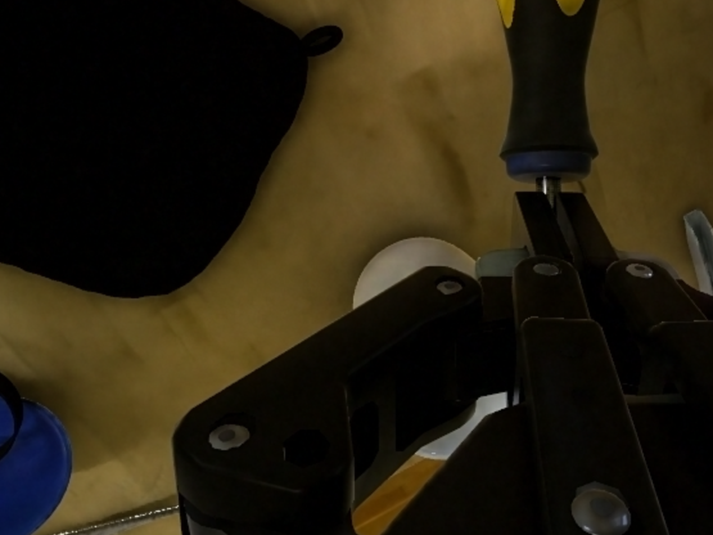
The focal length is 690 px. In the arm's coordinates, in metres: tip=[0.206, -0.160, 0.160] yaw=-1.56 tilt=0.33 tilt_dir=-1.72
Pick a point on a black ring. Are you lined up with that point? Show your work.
Black ring: pixel (12, 400)
Going straight down, the gripper lands at: (352, 39)
Gap right in the picture ≈ -0.180 m
Gap up in the picture ≈ -0.154 m
Picture right, in the arm's axes = (cos(yaw), sin(yaw)) = (cos(-1.56), sin(-1.56)) = (0.011, -1.000)
Picture up, in the arm's axes = (-sin(yaw), cos(yaw)) = (1.000, 0.011)
Move = gap right · picture right + gap up · picture up = -0.180 · (0.011, -1.000) + (-0.154) · (1.000, 0.011) = (-0.156, 0.178) m
Goal = tip + move = (0.206, -0.160) + (-0.156, 0.178) = (0.050, 0.018) m
Distance to move = √((-0.156)² + 0.178²) = 0.237 m
Lined up (within 0.02 m)? 0.237 ≥ 0.02, so no
